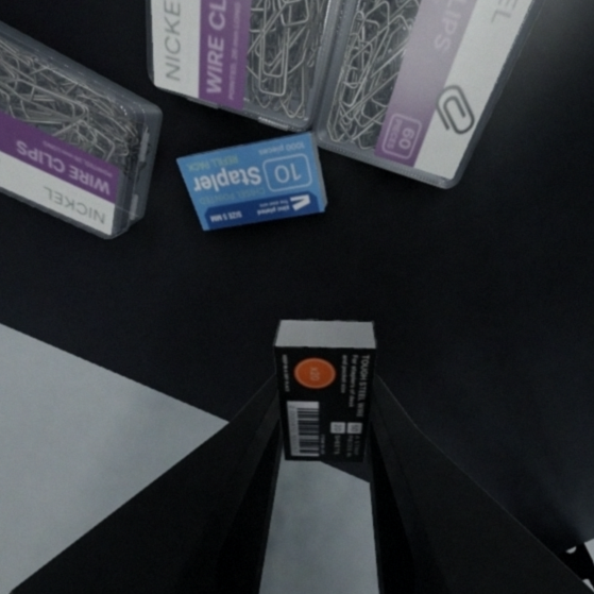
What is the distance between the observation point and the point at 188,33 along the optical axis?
10.1 cm

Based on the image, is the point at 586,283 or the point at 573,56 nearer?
the point at 573,56

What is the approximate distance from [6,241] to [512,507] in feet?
1.148

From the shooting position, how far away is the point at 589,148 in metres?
0.113

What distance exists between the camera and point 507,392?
17.3 centimetres

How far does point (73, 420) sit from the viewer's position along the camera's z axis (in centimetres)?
19.6

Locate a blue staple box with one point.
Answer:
(286, 185)

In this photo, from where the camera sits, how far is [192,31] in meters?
0.101

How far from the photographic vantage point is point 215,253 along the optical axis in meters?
0.163

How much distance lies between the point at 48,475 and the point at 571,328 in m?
0.263

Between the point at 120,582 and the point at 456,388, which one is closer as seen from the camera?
the point at 120,582

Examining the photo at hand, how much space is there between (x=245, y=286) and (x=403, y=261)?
0.076m

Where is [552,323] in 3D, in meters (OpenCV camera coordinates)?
(0.125, 0.013, 0.148)

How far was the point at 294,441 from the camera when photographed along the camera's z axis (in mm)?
108

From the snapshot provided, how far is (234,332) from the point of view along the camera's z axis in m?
0.184

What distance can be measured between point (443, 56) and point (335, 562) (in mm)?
247

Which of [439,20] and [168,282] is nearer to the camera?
[439,20]

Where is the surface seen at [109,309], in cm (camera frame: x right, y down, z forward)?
(-9.7, 0.8, 19.1)

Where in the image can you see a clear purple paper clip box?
[419,3]
